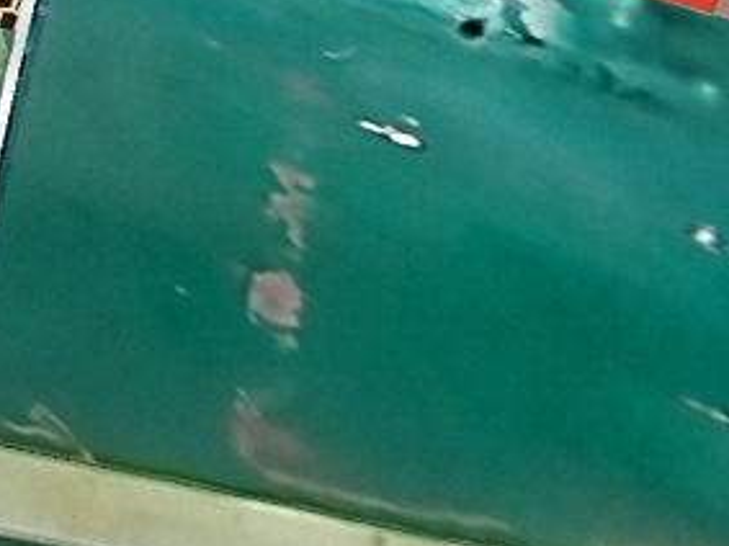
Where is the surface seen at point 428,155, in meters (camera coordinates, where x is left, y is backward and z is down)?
(-0.035, -1.104, -0.064)

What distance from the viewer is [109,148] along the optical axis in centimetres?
103.5

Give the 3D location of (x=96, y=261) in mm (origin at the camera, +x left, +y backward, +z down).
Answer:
(132, -996, -6)

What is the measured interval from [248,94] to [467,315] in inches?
6.65

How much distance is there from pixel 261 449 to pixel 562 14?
1.215 feet

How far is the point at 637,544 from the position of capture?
101.3 centimetres

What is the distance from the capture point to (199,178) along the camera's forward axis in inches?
41.10

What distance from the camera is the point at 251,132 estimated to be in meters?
1.07

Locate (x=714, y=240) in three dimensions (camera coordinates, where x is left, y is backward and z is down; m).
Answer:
(-0.199, -1.142, -0.018)

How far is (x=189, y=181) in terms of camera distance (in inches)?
40.98

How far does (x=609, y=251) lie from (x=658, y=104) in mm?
120

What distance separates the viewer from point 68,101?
3.420 ft

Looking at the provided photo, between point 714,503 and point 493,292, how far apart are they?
160 millimetres

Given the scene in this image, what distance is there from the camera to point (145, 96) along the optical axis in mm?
1061

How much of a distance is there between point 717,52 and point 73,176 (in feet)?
1.40

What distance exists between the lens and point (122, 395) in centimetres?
96.1

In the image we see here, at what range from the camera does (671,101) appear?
1.19m
